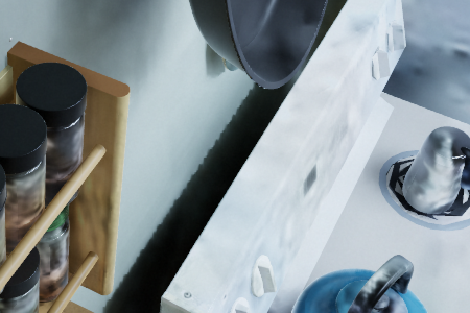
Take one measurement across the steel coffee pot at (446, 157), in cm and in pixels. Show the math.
Actual size: about 14.6 cm
Edge pixels: (423, 212), (465, 133)
Apparent size = sqrt((465 - 423)^2 + (212 - 133)^2) = 89 px
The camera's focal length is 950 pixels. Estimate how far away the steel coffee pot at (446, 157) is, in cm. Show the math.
Distance = focal length * actual size / apparent size = 950 * 14.6 / 89 = 155.8 cm
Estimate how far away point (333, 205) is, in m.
1.553
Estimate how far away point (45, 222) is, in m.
0.642
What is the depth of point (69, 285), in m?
0.763
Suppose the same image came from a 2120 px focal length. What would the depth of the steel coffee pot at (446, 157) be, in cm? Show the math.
Distance = focal length * actual size / apparent size = 2120 * 14.6 / 89 = 347.8 cm
